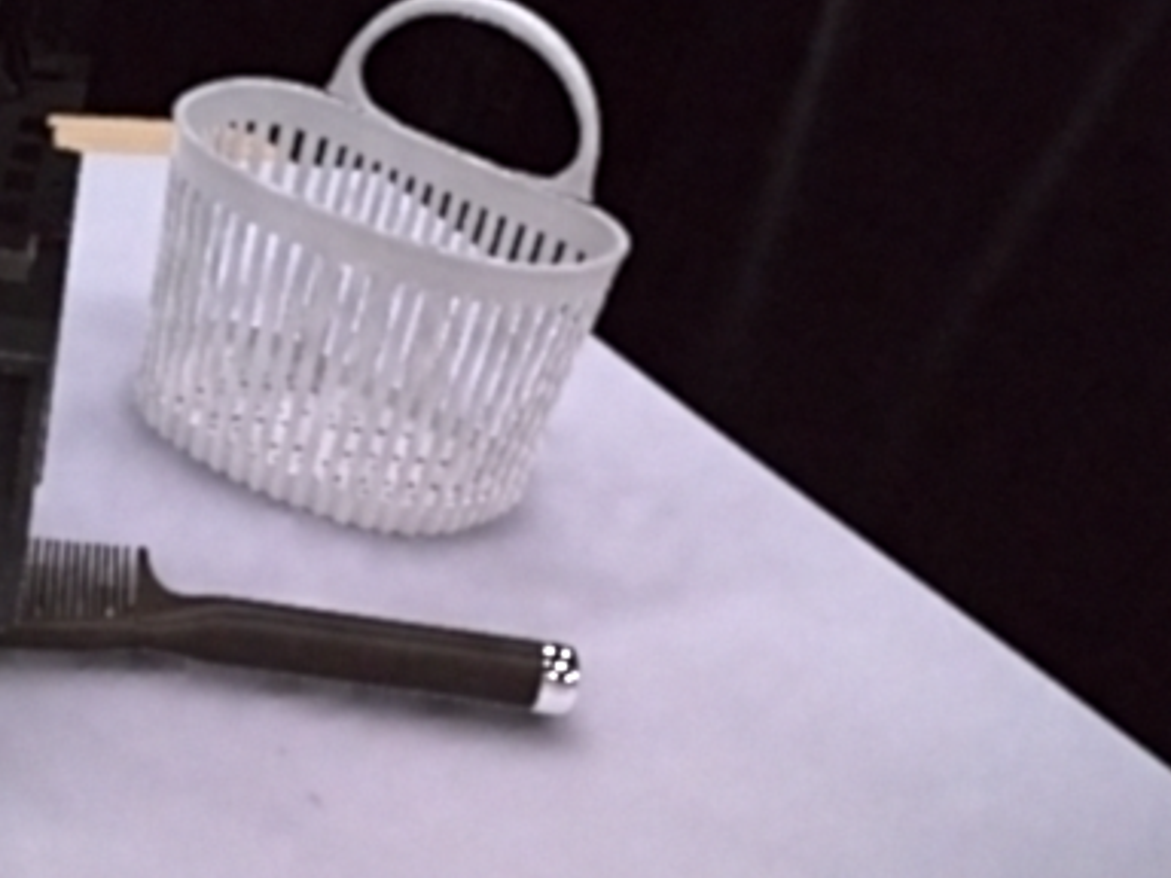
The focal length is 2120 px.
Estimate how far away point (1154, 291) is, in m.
1.42
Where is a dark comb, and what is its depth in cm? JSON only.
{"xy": [208, 617], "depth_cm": 52.5}
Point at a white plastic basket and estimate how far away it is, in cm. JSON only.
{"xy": [175, 373], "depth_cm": 62.8}
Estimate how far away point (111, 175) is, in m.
0.81
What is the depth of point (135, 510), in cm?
59.6
